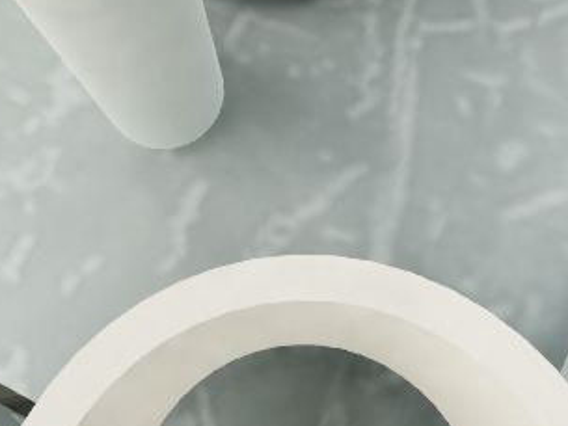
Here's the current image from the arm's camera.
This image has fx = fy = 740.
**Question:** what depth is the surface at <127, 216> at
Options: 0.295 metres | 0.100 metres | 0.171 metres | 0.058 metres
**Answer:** 0.171 metres

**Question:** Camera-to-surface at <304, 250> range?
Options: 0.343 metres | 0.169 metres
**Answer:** 0.169 metres

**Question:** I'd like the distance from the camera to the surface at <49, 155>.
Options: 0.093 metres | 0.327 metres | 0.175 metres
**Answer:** 0.175 metres

